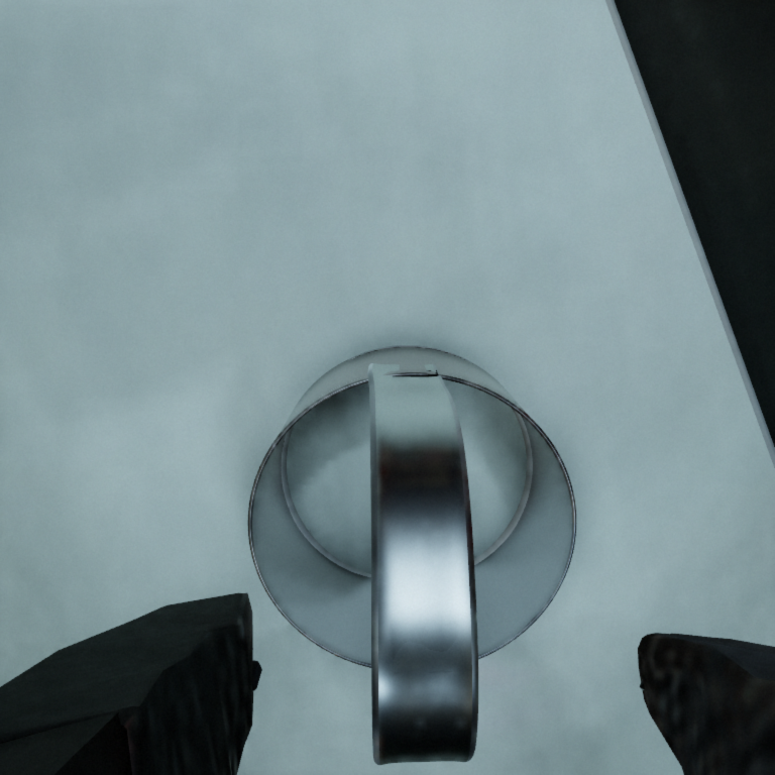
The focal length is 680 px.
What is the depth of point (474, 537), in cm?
15.5
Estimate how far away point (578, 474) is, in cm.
15.2
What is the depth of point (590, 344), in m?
0.146
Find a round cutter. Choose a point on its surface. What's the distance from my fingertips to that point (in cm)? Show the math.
Where the fingertips would meet: pixel (443, 630), depth ≈ 8.0 cm
Round cutter: pixel (492, 597), depth ≈ 13.7 cm
Forward = object depth - fingertip depth = 13.7 - 8.0 = 5.7 cm
Right of the fingertips ≈ 1.5 cm
Down from the fingertips ≈ 1.4 cm
Distance = sqrt(forward^2 + right^2 + down^2) = sqrt(5.7^2 + 1.5^2 + 1.4^2) = 6.1 cm
